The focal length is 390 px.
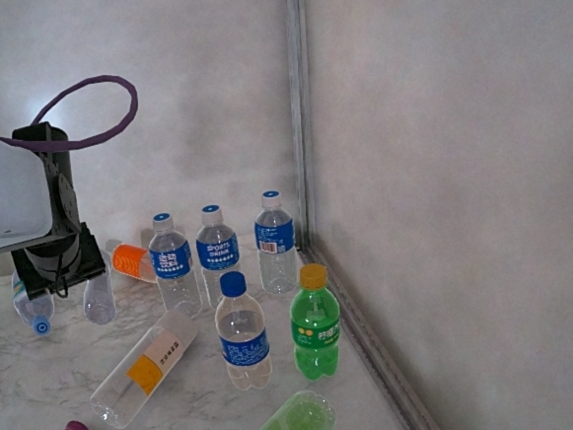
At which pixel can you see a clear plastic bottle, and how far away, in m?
[129, 373], 0.428 m

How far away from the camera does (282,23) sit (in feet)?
2.240

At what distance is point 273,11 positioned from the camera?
669 millimetres

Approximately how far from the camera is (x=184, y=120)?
71.6cm

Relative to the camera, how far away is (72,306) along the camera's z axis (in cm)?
63.8

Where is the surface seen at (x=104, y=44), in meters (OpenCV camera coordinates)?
(-0.336, -0.308, 0.615)

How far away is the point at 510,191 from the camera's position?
0.896 ft

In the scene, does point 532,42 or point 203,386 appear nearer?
point 532,42

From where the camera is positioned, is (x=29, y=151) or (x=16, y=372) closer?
(x=29, y=151)

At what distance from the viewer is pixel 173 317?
522 millimetres

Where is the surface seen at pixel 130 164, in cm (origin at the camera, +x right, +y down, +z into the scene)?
(-30.6, -9.8, 72.2)

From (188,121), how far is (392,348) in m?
0.540

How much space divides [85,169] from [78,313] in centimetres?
27.8

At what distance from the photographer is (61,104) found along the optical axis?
2.089ft

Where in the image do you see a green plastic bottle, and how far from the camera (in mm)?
(307, 319), 424 mm

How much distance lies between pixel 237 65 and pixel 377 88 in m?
0.337

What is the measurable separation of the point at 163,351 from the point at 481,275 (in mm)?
391

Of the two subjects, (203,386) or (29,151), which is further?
(203,386)

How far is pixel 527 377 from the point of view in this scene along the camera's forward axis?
27.2cm
